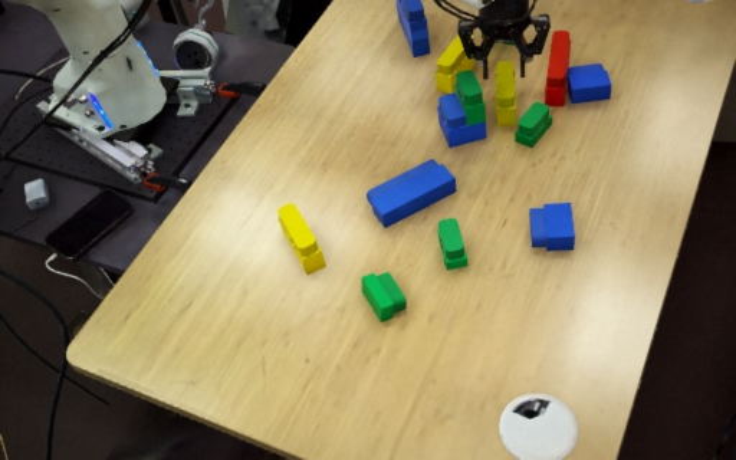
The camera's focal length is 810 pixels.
camera range to the grommet cap @ (554,437) ... 0.98 m
the green block @ (380,296) z-depth ... 1.11 m
depth to the phone @ (84,229) ... 1.37 m
nearer of the point at (604,39) and the blue block @ (431,177) ... The blue block @ (431,177)
distant one of the point at (180,380), the point at (109,81) ... The point at (109,81)
the yellow block @ (506,114) z distance from camera ... 1.31 m
spatial distance the grommet cap @ (554,437) to the point at (180,380) ... 0.50 m
